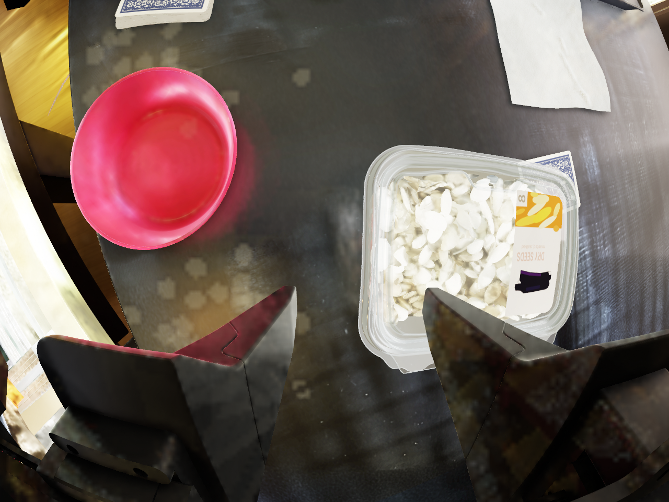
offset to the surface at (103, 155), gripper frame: Left by 18 cm, up by 5 cm, forward by 12 cm.
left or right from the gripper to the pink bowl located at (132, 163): Left.
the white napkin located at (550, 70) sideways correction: Right by 23 cm.
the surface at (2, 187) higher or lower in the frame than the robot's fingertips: Higher.
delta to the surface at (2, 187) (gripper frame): Left by 33 cm, up by 4 cm, forward by 11 cm.
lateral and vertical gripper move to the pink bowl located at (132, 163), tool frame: Left by 16 cm, up by 4 cm.
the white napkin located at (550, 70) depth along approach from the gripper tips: 23 cm.
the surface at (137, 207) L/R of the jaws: Left.
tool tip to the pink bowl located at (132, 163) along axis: 13 cm.
